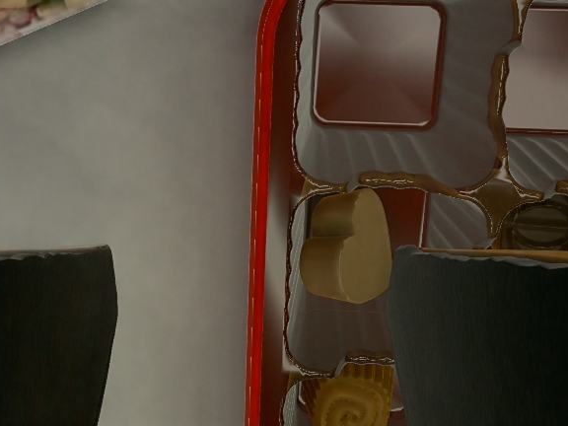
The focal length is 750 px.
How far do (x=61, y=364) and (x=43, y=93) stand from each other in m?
0.141

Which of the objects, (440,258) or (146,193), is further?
(146,193)

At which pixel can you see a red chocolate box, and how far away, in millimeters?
(264, 34), 139 millimeters

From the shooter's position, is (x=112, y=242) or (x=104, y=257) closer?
(x=104, y=257)

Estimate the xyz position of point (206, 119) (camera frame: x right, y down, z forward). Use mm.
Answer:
(-21, -25, 203)

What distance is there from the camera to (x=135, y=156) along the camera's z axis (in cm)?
20.6

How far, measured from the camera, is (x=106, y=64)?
0.200 m

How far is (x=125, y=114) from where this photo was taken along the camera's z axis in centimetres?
20.3

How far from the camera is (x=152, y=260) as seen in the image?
0.215m

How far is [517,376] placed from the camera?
0.055m

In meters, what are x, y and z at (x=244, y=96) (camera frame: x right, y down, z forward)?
(-0.011, -0.031, 0.201)

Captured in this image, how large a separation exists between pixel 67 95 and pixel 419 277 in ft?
0.474

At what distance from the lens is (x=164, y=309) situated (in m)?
0.219

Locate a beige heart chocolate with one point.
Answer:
[343, 258]

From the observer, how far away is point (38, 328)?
67 millimetres

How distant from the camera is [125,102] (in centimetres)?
20.2

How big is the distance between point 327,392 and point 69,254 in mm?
134

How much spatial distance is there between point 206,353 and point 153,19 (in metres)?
0.097

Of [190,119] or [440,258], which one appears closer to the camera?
[440,258]
